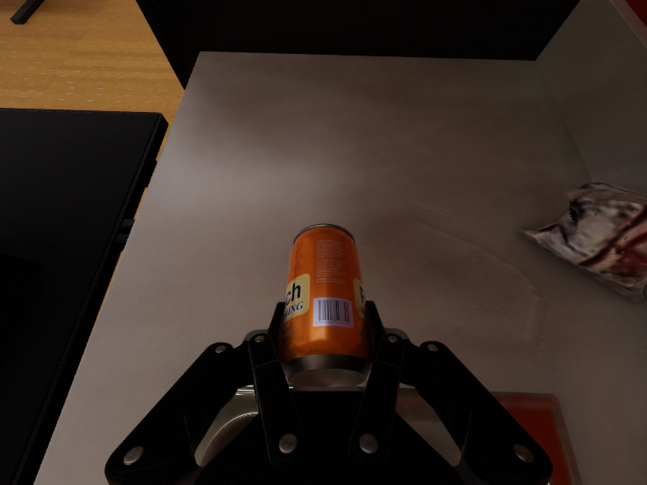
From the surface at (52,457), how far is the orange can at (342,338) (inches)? ~11.8 inches
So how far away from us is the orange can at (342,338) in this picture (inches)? ~5.1 inches
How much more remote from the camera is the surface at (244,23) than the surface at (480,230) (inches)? ~3.8 inches
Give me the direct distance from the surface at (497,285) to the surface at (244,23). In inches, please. ~21.1 inches
